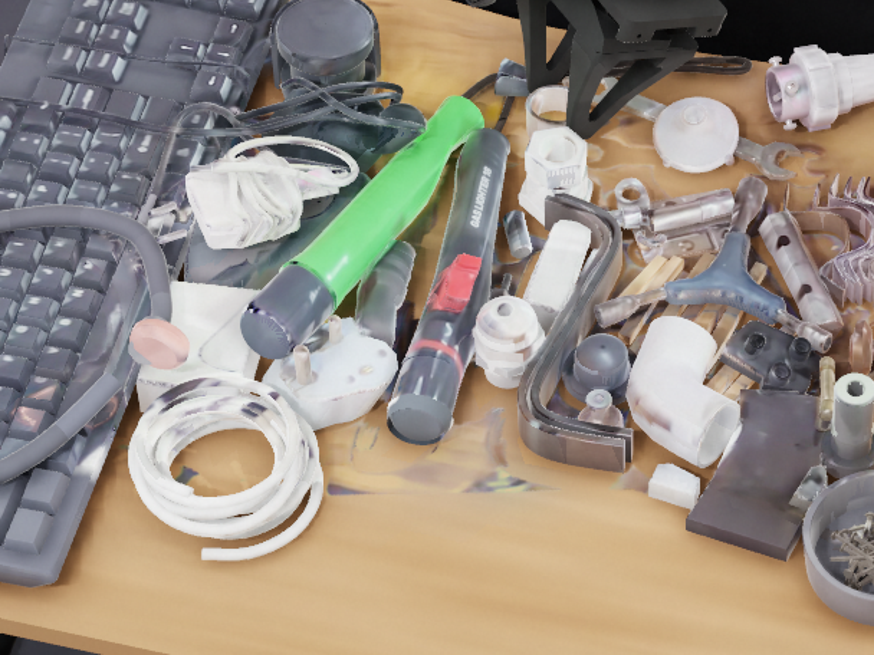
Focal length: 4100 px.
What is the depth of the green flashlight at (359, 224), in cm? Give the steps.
Actual size ≈ 2.8 cm
Opposite edges: (343, 208), (384, 248)
Size in pixels = sqrt((384 - 343)^2 + (248 - 208)^2) = 57 px
Distance from the camera = focal length * actual size / size in pixels = 4100 * 2.8 / 57 = 201.4 cm
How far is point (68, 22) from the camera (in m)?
2.10
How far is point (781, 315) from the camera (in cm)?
199.4
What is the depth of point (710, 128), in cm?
207.7
